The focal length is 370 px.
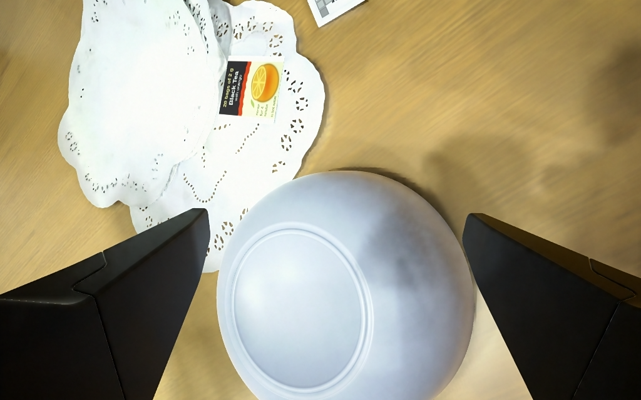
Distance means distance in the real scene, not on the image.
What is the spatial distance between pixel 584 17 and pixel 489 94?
0.060 m

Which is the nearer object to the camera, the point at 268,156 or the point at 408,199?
the point at 408,199

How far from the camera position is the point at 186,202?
0.342 meters

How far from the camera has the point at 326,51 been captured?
282 mm

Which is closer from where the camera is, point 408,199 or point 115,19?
point 408,199

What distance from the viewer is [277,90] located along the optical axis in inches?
11.69

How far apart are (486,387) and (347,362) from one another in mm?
91

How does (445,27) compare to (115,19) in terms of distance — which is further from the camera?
(115,19)

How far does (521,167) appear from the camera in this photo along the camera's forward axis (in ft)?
0.702

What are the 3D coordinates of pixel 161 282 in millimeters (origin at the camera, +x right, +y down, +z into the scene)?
(-35, 18, 82)

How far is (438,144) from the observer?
9.36 inches

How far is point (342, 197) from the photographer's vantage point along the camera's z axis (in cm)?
20.6

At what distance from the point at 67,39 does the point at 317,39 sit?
0.370m

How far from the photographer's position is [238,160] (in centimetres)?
31.5

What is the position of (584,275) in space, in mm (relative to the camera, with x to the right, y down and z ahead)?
(51, 15, 72)

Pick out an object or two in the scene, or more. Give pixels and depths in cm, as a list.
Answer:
- tea bag packet (260, 76): 30.6 cm
- grey bowl (323, 278): 19.6 cm
- white paper doily (251, 179): 30.7 cm

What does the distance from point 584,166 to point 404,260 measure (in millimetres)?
111

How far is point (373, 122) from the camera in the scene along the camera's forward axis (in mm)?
260
